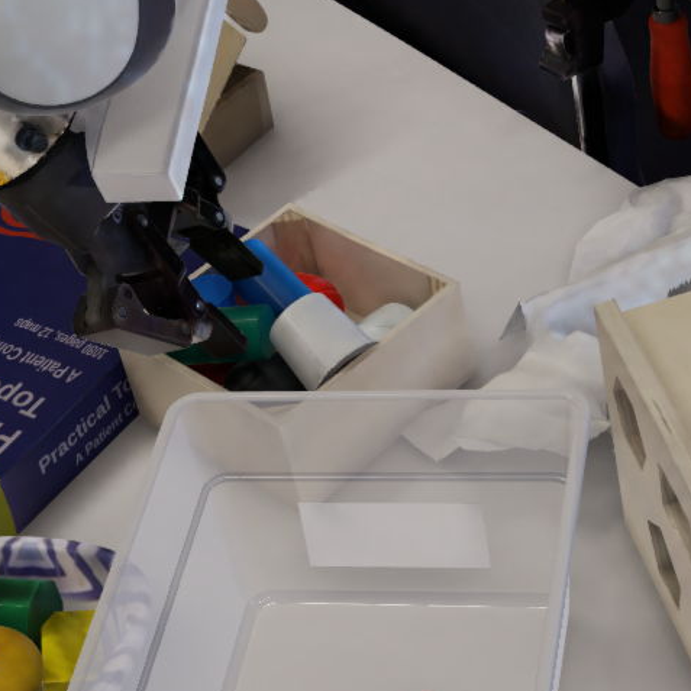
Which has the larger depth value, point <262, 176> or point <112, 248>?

point <262, 176>

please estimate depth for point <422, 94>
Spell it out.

one hundred thirty-eight centimetres

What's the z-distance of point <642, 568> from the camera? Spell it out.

one hundred four centimetres

